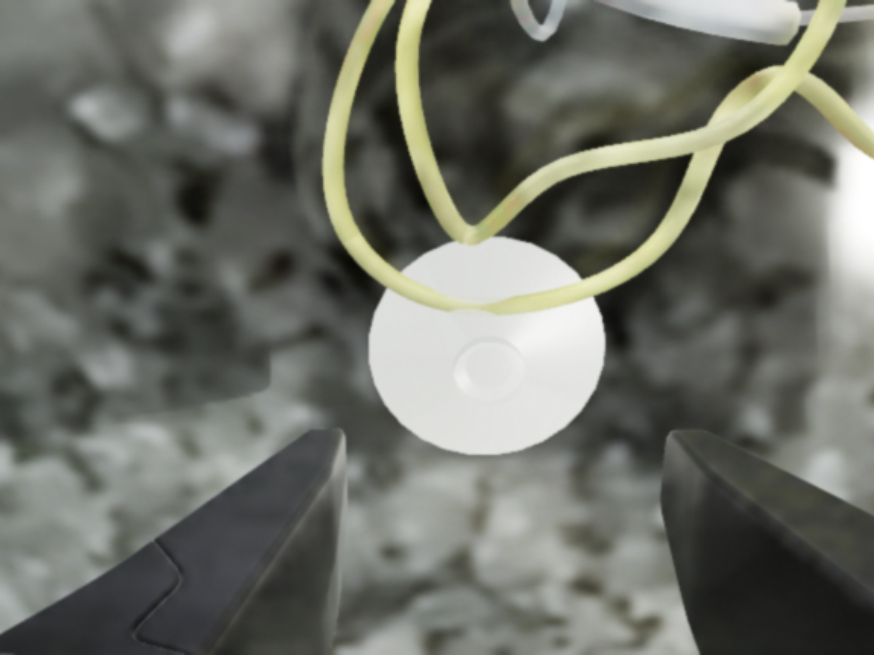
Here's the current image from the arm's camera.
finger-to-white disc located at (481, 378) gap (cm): 1.4
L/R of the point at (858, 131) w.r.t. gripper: right
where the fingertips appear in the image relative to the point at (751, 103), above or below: below
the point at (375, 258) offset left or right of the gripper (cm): left 1.6
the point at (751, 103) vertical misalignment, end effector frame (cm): up 4.2
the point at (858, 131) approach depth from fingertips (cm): 1.7
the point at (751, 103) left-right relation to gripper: right
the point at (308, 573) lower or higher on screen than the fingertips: lower
